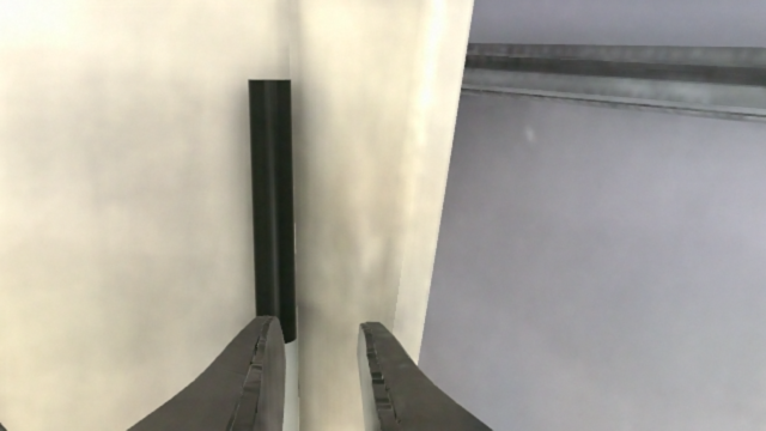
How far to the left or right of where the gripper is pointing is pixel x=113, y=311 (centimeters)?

4.0cm to the left, more or less.

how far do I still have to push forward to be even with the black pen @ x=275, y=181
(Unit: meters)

It's 0.033m.

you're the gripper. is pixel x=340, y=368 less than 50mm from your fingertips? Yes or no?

yes

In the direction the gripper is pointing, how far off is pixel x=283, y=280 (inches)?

0.8in along the approach axis.

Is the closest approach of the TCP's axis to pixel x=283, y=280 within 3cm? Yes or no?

yes

